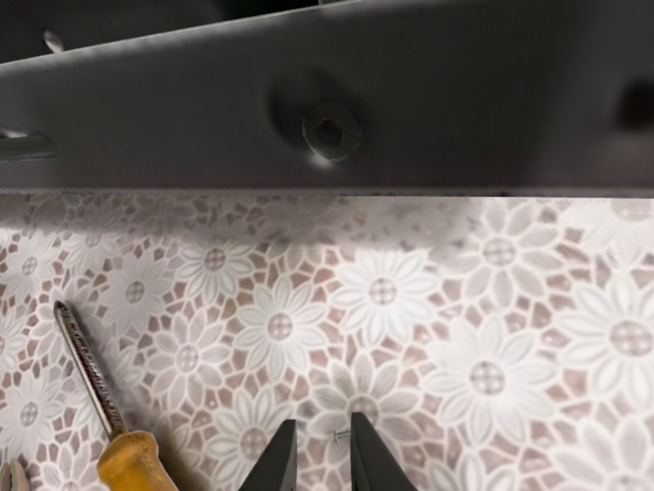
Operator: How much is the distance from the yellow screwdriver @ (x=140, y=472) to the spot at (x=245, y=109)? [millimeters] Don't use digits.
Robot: One hundred thirty-five millimetres.
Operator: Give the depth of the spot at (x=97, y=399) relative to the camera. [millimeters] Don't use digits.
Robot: One hundred forty-eight millimetres.
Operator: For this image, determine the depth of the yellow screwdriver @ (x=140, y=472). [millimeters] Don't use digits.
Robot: One hundred thirty millimetres.
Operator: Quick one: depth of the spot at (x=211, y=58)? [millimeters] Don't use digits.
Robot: Thirty-three millimetres.
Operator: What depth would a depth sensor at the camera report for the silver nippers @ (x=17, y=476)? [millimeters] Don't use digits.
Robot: One hundred fifty-seven millimetres.
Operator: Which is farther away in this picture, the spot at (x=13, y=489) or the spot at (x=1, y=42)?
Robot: The spot at (x=13, y=489).
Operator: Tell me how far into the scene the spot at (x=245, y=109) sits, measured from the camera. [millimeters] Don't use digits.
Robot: Thirty-five millimetres.
